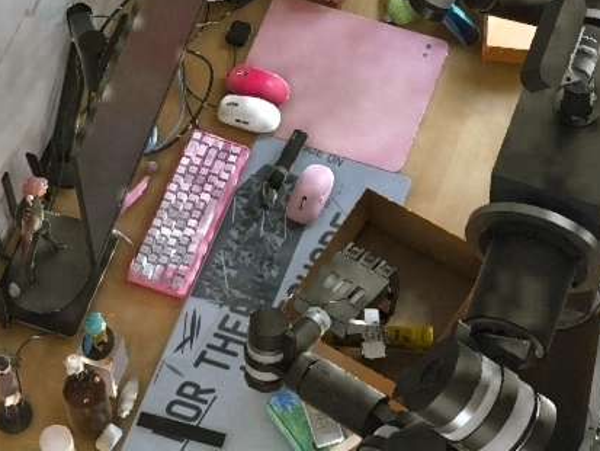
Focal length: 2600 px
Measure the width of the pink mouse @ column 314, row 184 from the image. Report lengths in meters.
0.06m
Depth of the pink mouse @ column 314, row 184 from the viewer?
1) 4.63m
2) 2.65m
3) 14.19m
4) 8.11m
1)
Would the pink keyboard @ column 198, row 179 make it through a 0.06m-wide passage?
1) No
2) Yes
1)
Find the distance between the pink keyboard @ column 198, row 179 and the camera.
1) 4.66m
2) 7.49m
1)
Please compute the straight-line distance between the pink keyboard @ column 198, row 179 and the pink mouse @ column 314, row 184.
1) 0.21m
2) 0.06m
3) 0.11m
1)
